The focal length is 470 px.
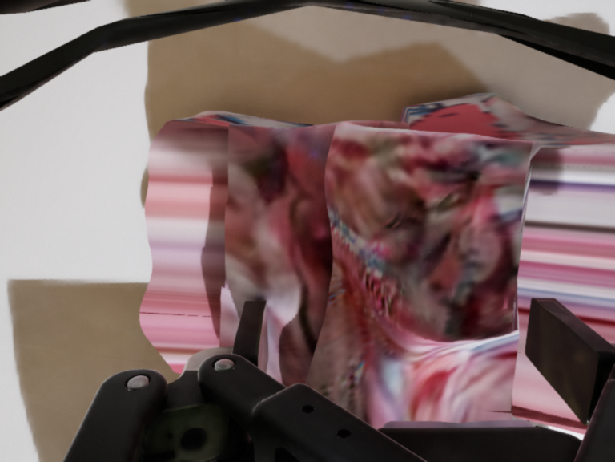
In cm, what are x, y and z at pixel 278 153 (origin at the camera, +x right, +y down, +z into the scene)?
(-1.0, -2.6, 15.8)

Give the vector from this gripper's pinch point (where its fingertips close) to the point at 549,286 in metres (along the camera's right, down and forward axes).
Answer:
(0.063, -0.007, 0.011)

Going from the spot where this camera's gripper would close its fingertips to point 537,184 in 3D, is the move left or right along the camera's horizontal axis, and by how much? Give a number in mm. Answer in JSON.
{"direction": "right", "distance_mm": 55}

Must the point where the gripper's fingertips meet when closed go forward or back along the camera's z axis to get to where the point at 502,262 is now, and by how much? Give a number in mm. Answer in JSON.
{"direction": "back", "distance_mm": 50}

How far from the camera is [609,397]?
90mm

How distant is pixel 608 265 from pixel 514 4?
0.12 metres

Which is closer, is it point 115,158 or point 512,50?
point 512,50

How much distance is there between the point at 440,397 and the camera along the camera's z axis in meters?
0.14

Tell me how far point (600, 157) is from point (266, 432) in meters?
0.15

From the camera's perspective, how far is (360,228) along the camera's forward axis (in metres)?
0.13

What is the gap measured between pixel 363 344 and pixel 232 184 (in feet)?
0.22

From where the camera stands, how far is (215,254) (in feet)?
0.68

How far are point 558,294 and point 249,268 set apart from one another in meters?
0.12

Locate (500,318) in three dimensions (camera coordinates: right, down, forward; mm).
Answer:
(50, 23, 122)

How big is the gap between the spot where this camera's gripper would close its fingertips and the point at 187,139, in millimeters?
106

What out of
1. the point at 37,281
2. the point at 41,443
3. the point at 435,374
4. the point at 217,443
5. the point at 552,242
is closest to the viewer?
the point at 217,443

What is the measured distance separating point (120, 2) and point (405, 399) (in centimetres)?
23.8

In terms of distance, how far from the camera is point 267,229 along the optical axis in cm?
15.8

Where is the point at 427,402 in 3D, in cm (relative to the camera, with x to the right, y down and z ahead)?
(3.6, 5.1, 14.1)

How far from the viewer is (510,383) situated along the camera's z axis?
5.91 inches

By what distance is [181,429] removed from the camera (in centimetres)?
10.3

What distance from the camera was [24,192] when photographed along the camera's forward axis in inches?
11.51

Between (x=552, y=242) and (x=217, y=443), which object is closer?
(x=217, y=443)

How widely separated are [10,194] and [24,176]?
17 millimetres

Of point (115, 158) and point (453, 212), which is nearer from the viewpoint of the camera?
point (453, 212)

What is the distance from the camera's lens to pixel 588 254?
17.3cm

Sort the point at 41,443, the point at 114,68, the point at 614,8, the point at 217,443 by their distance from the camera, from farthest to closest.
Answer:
1. the point at 41,443
2. the point at 114,68
3. the point at 614,8
4. the point at 217,443
